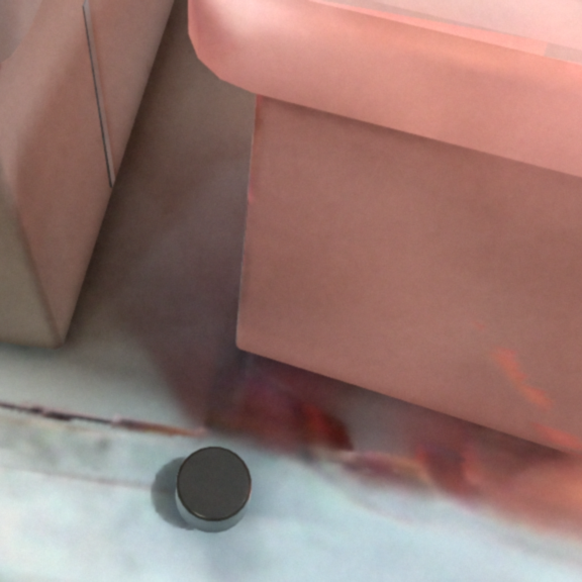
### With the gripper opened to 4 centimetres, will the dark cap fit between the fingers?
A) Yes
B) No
A) Yes

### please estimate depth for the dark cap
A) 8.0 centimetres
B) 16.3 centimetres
B) 16.3 centimetres

